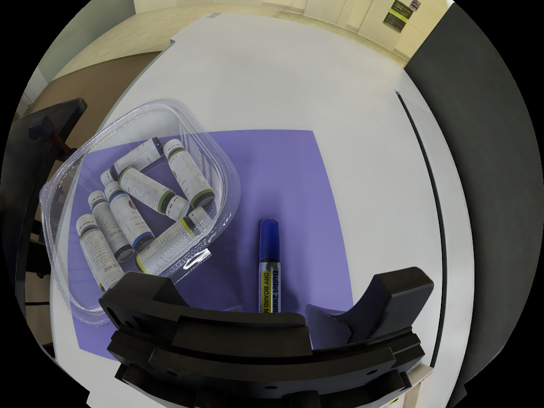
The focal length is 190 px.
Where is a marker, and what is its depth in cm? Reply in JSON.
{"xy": [266, 304], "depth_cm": 13.8}
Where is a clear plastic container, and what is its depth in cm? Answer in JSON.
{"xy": [169, 188], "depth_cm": 10.8}
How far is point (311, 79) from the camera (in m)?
0.285
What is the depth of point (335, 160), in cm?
22.5
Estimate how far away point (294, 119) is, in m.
0.238
